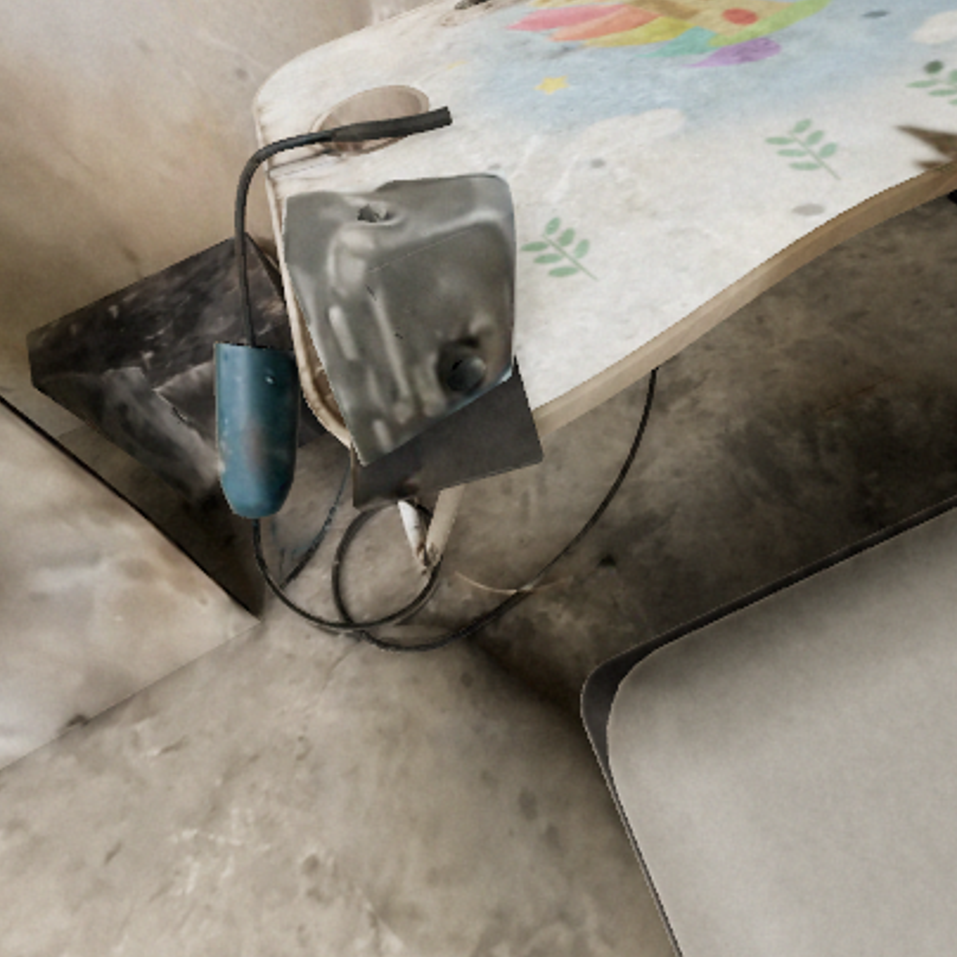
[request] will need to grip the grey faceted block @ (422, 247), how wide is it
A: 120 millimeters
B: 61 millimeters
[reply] B
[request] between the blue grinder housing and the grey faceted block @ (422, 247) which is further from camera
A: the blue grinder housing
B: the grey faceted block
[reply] A
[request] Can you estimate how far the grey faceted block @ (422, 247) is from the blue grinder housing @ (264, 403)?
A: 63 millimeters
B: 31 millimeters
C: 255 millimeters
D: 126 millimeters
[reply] C
